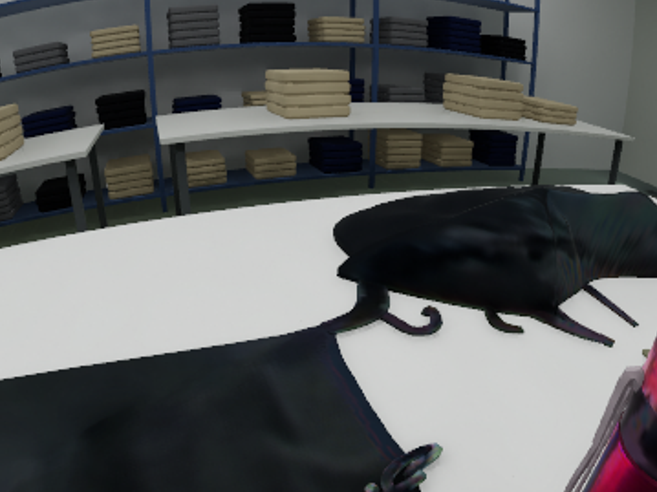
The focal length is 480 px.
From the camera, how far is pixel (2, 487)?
Around 28.6 cm.
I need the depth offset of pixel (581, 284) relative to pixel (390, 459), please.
Around 29.9 cm.
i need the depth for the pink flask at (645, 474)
Around 14.8 cm.
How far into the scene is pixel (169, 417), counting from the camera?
Around 38.1 cm.
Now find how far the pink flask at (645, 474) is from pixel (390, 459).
Around 23.2 cm.
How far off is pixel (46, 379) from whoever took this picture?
Around 41.9 cm.
